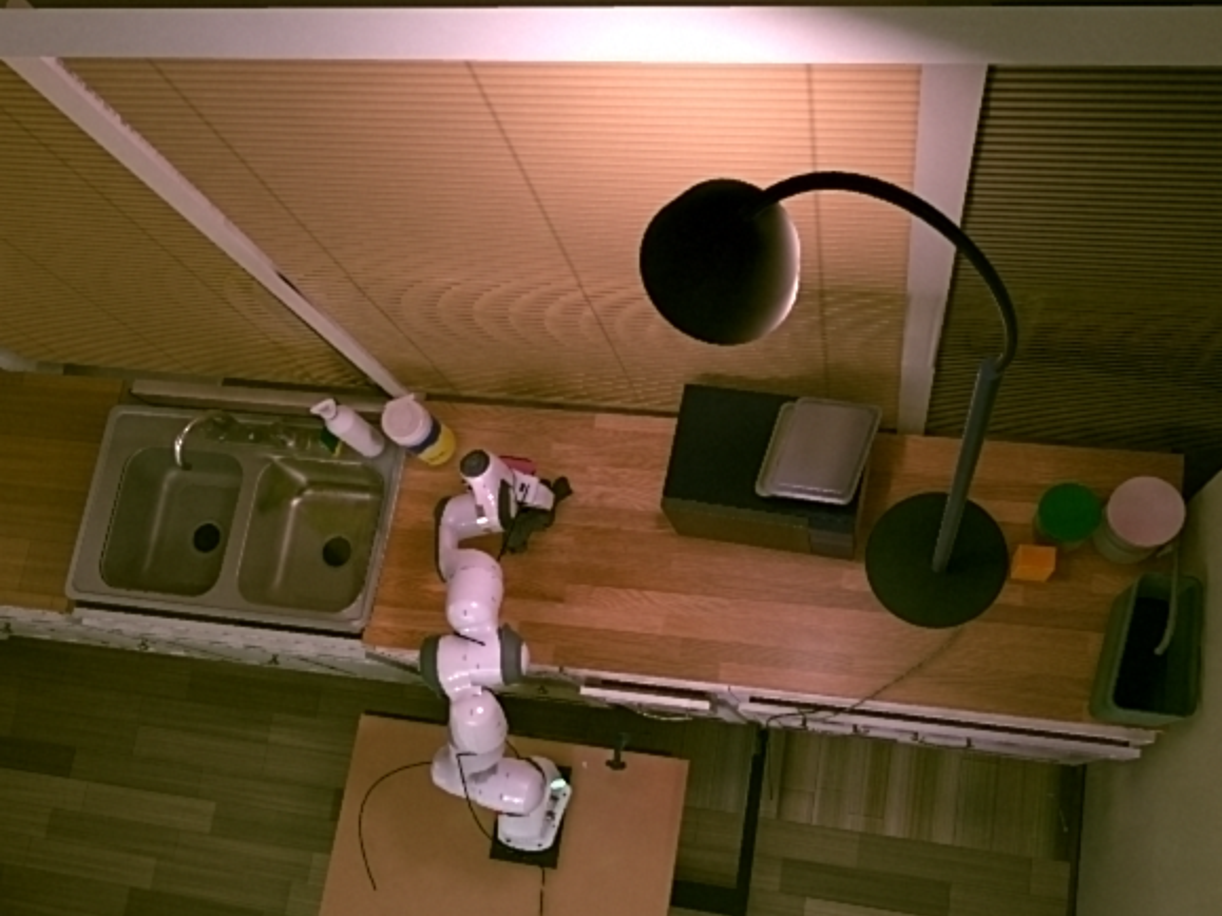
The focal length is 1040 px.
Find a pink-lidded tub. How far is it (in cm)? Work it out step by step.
Position in the image: (1138, 530)
Endpoints: (1102, 554), (1172, 485)
Apparent span = √((1172 - 1102)² + (554 - 485)²) = 98 px
Real span ≈ 21.8 cm
Distance = focal length · real span / apparent span = 1040 · 21.8 / 98 = 231.3 cm
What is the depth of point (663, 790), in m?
2.52
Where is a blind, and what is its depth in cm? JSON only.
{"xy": [112, 279], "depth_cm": 227.8}
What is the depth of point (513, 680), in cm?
203.7
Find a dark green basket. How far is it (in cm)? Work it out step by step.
Position in the image: (1157, 627)
Endpoints: (1140, 725), (1154, 572)
Apparent span = √((1154 - 1140)² + (725 - 572)²) = 154 px
Real span ≈ 32.3 cm
Distance = focal length · real span / apparent span = 1040 · 32.3 / 154 = 218.1 cm
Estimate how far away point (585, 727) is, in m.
3.38
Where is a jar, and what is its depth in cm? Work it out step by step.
Position in the image: (1073, 509)
Endpoints: (1038, 506), (1095, 530)
Apparent span = √((1095 - 1038)² + (530 - 506)²) = 62 px
Real span ≈ 12.5 cm
Distance = focal length · real span / apparent span = 1040 · 12.5 / 62 = 209.7 cm
